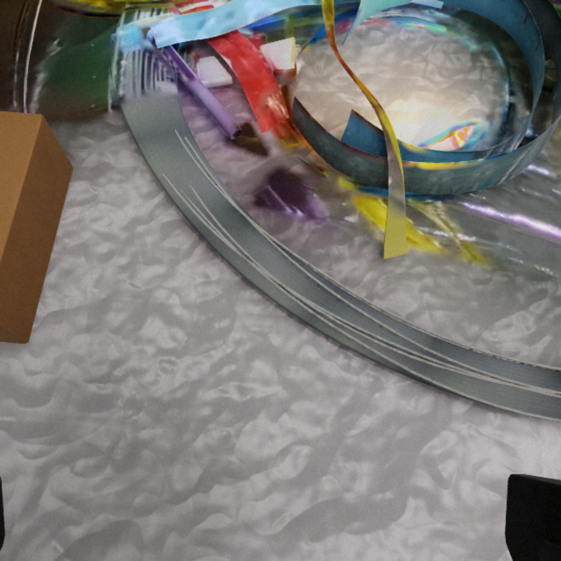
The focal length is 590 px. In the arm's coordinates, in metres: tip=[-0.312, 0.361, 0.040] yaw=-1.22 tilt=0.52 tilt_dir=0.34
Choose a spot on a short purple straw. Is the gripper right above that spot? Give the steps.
Short purple straw: at (210, 108)
Spot straight below the gripper: (264, 511)
Gap right in the picture ≈ -0.024 m
Gap up in the picture ≈ 0.161 m
Picture right, in the arm's axes = (cos(yaw), sin(yaw)) = (cos(-1.22), sin(-1.22)) = (0.344, -0.939)
Picture up, in the arm's axes = (-sin(yaw), cos(yaw)) = (0.939, 0.344)
Move = gap right × picture right + gap up × picture up = -0.024 × (0.344, -0.939) + 0.161 × (0.939, 0.344) = (0.143, 0.078) m
Target = tip + move = (-0.312, 0.361) + (0.143, 0.078) = (-0.169, 0.439) m
Distance to move = √(0.143² + 0.078²) = 0.163 m
Lined up (within 0.02 m)? 0.163 ≥ 0.02, so no
